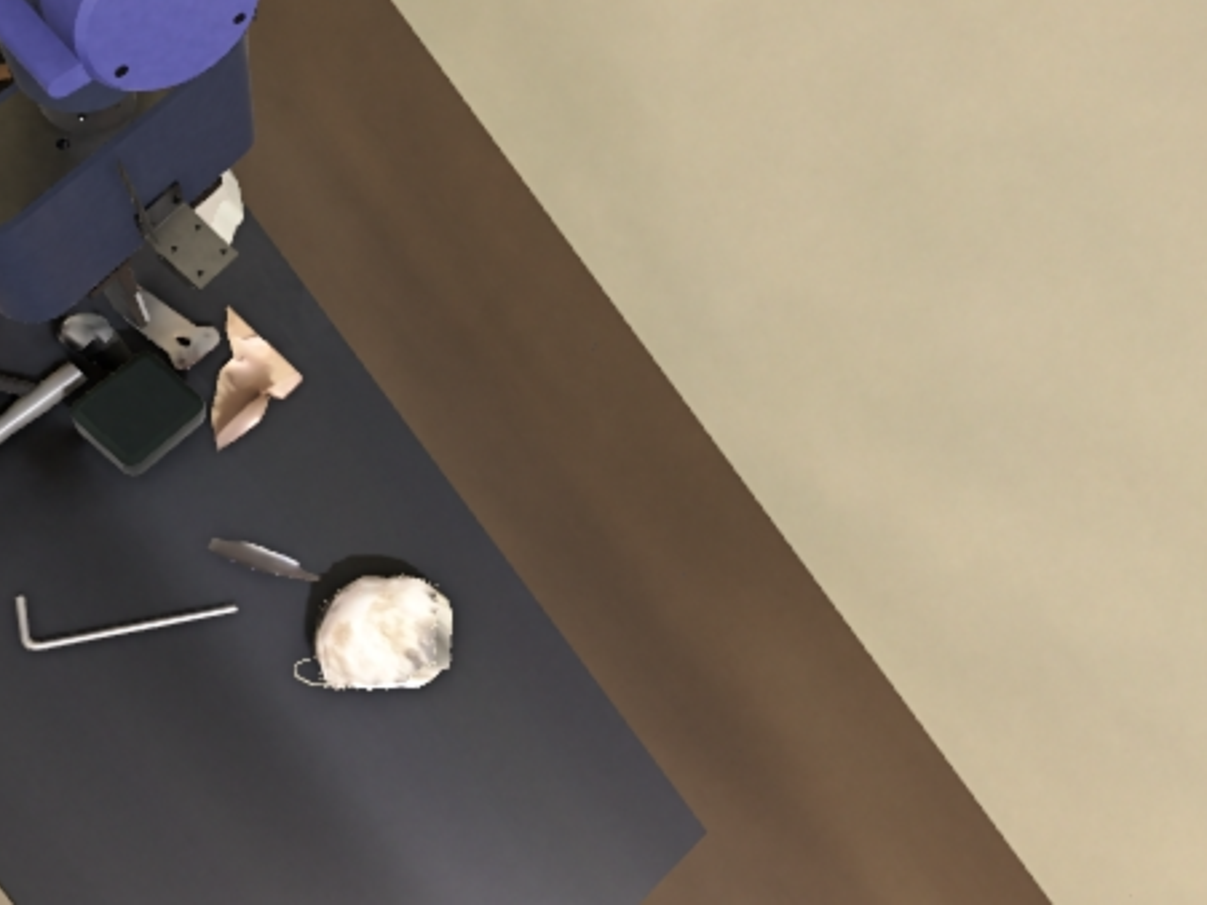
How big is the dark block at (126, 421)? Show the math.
Real size: about 5.8 cm
Endpoints: (96, 448), (179, 377)
Apparent size = sqrt((179 - 96)^2 + (448 - 377)^2) = 109 px
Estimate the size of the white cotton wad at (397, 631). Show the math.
Real size: about 7.9 cm
Endpoints: (315, 631), (452, 631)
Apparent size = 452 - 315 = 137 px
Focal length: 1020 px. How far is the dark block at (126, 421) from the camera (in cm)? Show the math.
Depth = focal length * real size / apparent size = 1020 * 5.8 / 109 = 54.3 cm
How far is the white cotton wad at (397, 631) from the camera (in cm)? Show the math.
Depth = focal length * real size / apparent size = 1020 * 7.9 / 137 = 58.8 cm
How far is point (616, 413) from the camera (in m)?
0.632
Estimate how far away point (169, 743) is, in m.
0.564
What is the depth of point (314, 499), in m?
0.628
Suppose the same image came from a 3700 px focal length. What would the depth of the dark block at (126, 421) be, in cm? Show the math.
Depth = focal length * real size / apparent size = 3700 * 5.8 / 109 = 196.9 cm
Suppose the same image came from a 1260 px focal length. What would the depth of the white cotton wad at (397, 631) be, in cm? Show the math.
Depth = focal length * real size / apparent size = 1260 * 7.9 / 137 = 72.7 cm
